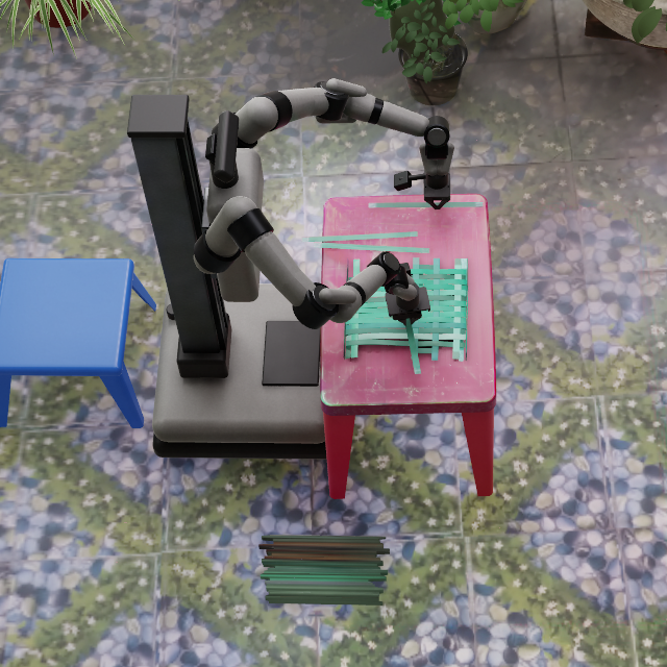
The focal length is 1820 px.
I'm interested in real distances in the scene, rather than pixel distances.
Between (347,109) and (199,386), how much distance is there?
86.8cm

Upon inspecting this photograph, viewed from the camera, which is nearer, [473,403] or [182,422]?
[473,403]

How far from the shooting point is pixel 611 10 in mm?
5271

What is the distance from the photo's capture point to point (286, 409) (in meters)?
4.761

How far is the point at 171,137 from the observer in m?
3.964

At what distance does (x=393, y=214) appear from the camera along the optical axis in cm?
471.2

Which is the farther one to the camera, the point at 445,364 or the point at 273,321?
the point at 273,321

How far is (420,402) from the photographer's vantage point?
14.493 ft

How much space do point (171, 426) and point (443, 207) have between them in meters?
0.909

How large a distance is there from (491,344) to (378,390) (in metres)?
0.305

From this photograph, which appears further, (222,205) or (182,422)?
(182,422)

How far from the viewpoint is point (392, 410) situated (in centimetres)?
443.9

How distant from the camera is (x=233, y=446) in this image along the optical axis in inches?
189.50

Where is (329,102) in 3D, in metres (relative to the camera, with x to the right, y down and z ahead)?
(-0.009, -0.556, 4.386)

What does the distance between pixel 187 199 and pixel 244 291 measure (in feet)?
1.152

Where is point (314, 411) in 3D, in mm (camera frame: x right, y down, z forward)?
(-50, 203, 4753)

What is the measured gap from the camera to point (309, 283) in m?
4.024

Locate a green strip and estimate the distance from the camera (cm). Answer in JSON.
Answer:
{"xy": [394, 248], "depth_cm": 465.4}
